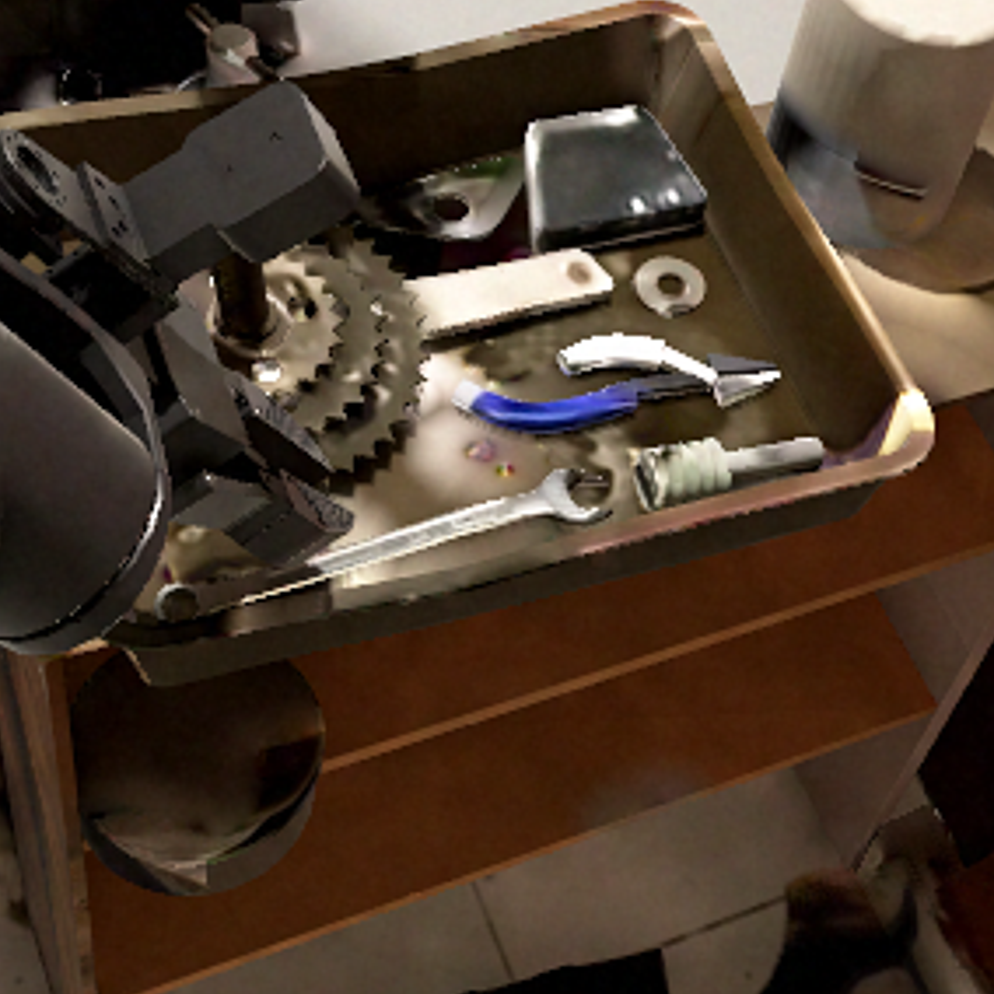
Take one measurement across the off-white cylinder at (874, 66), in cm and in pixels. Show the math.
True size ~ 10.7 cm
Opposite edges: (795, 34), (987, 111)
Apparent size = sqrt((987 - 795)**2 + (111 - 34)**2) = 207 px
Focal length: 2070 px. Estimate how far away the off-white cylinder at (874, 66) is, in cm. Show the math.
Depth = focal length * true size / apparent size = 2070 * 10.7 / 207 = 107.0 cm
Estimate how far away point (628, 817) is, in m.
1.391
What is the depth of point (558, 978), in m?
1.515
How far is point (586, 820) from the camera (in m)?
1.383
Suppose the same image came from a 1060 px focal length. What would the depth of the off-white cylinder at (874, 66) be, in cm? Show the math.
Depth = focal length * true size / apparent size = 1060 * 10.7 / 207 = 54.8 cm
